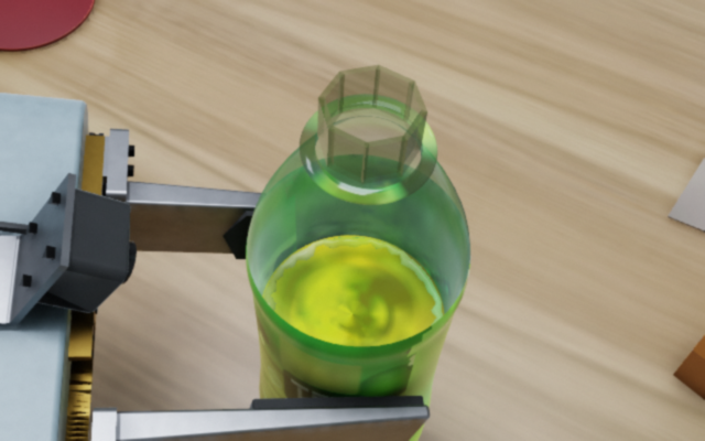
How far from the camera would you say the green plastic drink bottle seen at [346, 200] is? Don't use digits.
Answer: one hundred eighty-three millimetres
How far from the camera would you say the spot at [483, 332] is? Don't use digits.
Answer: four hundred eleven millimetres
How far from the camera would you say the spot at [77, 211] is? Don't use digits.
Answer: two hundred six millimetres
